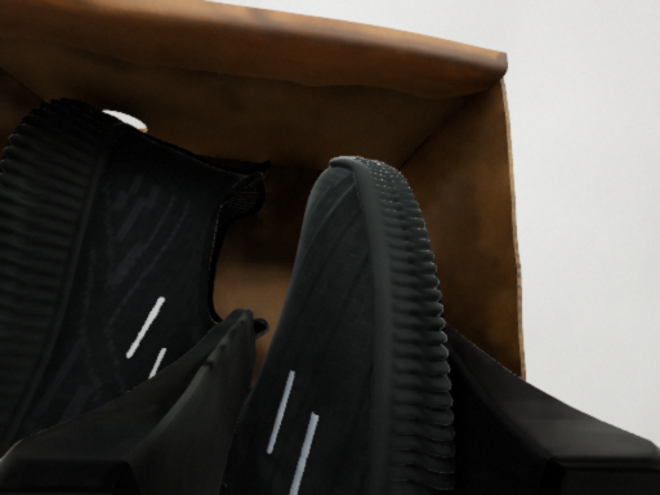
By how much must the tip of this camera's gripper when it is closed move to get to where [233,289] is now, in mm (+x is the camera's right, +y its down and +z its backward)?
(-63, -2, -96)

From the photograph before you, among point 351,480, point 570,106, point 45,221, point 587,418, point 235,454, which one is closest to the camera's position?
point 587,418

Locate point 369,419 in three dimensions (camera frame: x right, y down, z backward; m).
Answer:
(0.010, 0.042, -0.080)

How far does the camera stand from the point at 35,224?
0.414 feet

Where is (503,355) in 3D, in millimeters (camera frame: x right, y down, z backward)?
(62, 38, -118)

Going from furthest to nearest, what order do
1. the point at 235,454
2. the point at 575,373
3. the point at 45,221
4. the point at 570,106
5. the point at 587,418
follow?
the point at 570,106, the point at 575,373, the point at 45,221, the point at 235,454, the point at 587,418

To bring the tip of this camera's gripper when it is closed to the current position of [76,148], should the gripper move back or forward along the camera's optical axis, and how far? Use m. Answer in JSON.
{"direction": "forward", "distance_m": 0.019}

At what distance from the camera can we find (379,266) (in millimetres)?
84

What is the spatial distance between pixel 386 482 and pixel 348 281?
4.9cm

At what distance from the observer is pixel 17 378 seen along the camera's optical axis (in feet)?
0.372

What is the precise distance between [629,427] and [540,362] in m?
0.087

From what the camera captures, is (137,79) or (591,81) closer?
(137,79)

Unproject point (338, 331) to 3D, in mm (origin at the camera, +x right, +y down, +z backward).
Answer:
(2, 22, -85)

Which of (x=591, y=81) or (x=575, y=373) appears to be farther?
(x=591, y=81)

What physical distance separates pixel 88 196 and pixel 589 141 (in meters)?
0.362

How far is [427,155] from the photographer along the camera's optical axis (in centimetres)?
18.5

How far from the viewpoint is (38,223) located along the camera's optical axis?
0.126 meters

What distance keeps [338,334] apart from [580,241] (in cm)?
27.4

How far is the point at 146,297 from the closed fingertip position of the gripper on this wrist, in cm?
7.5

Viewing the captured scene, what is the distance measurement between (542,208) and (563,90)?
0.366 feet

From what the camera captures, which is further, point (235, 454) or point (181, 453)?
point (235, 454)

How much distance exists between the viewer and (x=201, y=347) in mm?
90

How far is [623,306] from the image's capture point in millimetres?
266

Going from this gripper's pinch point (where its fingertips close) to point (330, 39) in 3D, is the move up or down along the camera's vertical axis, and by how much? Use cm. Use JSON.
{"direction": "up", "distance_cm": 10.1}

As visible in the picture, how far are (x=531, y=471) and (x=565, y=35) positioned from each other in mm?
379

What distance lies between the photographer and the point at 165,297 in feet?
0.435

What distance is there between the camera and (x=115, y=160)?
14.5cm
